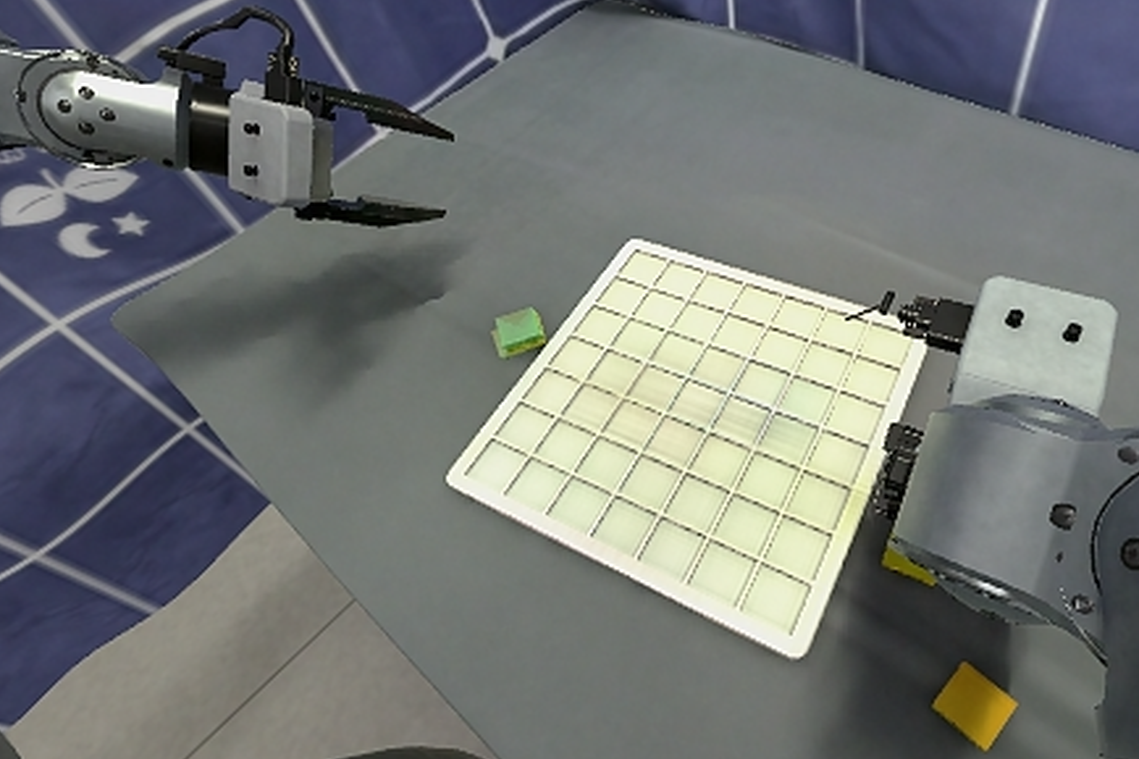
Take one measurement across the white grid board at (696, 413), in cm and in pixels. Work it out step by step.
Physical size ~ 22.6 cm
Opposite edges: (551, 341), (868, 500)
Apparent size = sqrt((868 - 551)**2 + (500 - 341)**2) = 355 px
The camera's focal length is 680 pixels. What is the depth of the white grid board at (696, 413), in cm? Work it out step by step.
Depth = focal length * physical size / apparent size = 680 * 22.6 / 355 = 43.3 cm
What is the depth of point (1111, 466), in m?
0.147
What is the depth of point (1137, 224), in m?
0.482
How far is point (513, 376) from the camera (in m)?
0.455
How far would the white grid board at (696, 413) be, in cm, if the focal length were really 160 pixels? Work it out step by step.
Depth = focal length * physical size / apparent size = 160 * 22.6 / 355 = 10.2 cm
